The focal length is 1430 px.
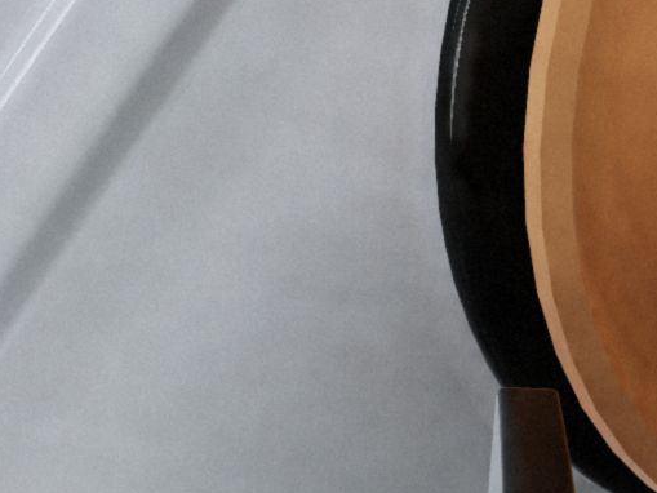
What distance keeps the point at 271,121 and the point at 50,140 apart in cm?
3.9

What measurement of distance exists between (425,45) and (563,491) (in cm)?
12.7

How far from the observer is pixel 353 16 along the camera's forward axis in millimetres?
246

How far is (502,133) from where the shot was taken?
254 mm

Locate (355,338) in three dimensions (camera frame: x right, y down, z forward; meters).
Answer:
(0.005, 0.017, 0.262)

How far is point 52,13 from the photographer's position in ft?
0.732

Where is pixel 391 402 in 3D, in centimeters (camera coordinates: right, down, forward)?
(1.2, 2.9, 26.8)

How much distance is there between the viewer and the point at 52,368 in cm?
24.3

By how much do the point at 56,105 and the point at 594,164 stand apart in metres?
0.088

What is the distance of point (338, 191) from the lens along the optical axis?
254 mm

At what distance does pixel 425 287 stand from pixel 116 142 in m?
0.064

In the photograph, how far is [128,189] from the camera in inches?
9.46

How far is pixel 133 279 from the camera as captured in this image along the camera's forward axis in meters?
0.244

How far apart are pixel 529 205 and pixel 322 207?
2.02 inches

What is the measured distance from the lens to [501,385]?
0.896 feet

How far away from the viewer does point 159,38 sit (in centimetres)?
22.9

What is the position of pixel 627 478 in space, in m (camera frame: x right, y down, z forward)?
(0.061, 0.047, 0.286)
